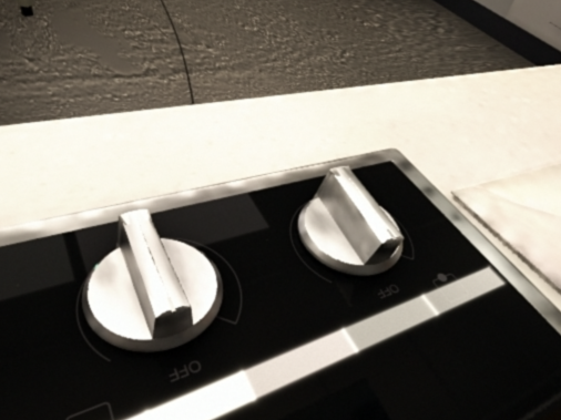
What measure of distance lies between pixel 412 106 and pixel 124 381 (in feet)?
0.741

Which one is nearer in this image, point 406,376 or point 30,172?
point 406,376

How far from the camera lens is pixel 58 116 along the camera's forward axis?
162.8 cm

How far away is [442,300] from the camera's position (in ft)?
0.477

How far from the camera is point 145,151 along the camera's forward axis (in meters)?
0.189

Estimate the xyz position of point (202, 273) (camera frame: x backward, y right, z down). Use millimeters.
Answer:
(-131, -25, 21)

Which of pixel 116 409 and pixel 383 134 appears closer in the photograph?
pixel 116 409

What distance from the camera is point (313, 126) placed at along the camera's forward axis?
0.743 feet

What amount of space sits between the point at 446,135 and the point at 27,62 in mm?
2086

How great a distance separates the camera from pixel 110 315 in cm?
11.6

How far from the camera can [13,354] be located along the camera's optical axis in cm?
10.9

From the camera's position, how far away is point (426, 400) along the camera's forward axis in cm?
11.7

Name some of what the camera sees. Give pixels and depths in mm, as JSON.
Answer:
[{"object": "stove knob", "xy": [156, 287], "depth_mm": 108}]

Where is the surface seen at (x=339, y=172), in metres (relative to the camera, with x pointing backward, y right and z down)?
(-0.156, 0.022, -0.014)

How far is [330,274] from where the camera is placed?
146 millimetres

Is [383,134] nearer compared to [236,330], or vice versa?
[236,330]

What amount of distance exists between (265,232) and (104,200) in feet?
0.212

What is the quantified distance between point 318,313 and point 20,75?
2055 mm
